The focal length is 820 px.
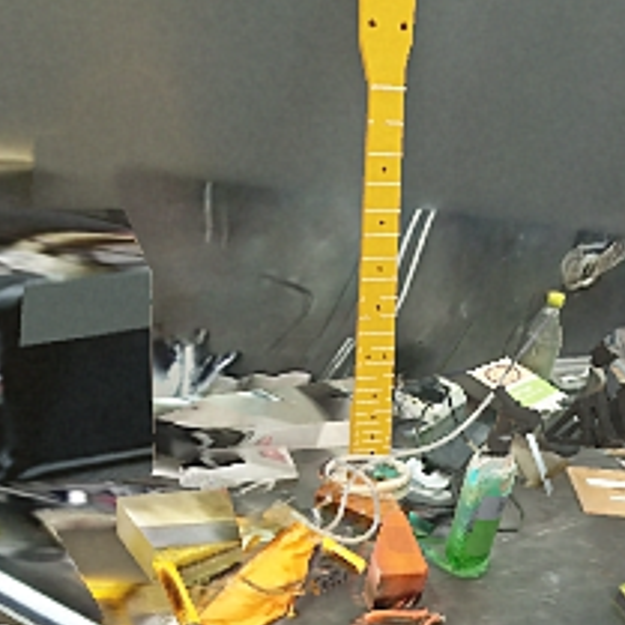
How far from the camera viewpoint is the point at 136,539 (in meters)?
0.898

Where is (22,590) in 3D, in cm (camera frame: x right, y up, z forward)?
(-29.6, -28.2, 80.7)

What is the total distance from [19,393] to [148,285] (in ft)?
0.623

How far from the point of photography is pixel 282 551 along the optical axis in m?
0.908

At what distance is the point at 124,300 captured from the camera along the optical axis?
36.38 inches

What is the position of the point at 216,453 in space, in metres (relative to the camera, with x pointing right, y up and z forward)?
(-0.125, -0.186, 1.068)

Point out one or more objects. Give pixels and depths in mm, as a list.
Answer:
- pale yellow block (151, 527): 883 mm

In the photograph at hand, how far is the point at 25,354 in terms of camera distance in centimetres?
91.4

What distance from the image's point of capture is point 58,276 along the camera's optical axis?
0.889 meters

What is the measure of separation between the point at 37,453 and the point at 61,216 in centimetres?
27.6

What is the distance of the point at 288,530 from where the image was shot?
3.050 feet

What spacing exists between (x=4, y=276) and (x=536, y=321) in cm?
79.7

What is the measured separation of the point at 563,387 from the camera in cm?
135.8

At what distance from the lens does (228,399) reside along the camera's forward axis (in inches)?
45.60

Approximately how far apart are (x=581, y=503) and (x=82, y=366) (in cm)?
68.4
